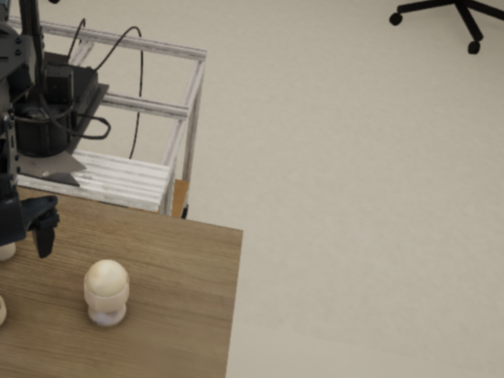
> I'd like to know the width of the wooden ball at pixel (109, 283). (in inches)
1.6 in.
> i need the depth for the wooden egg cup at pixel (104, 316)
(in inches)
23.2 in.
